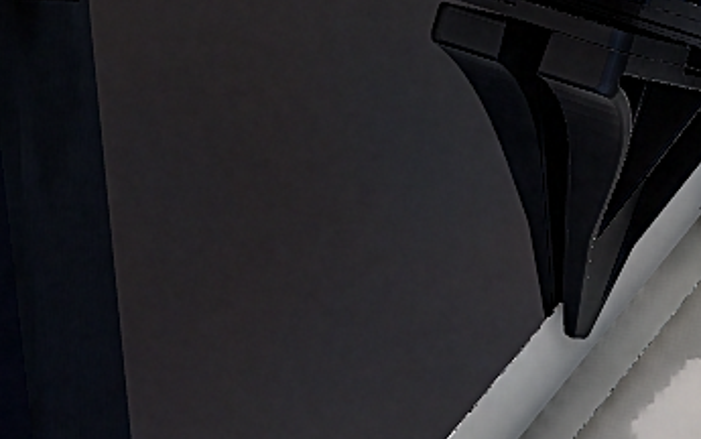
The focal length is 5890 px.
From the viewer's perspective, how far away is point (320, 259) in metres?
2.973

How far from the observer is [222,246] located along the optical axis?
9.796 ft

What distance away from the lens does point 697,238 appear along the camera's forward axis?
163.8 cm

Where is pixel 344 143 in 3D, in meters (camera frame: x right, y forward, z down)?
(-0.003, 3.053, -0.039)

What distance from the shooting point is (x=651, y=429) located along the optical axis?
157.6 centimetres

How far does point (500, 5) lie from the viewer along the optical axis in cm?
149.3

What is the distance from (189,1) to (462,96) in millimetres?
176

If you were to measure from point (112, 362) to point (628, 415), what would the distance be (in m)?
0.435

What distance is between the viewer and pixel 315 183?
3025mm

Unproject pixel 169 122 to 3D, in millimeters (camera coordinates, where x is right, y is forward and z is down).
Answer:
(-94, 3076, -50)

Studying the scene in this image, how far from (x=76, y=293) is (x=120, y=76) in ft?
3.939

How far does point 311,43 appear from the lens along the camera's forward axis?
312.8 cm

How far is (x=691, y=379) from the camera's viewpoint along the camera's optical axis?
1.593 metres

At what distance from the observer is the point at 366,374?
2894 millimetres

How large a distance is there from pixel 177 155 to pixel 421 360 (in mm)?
221

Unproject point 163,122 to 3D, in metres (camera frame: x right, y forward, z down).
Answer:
(-0.098, 3.076, -0.050)
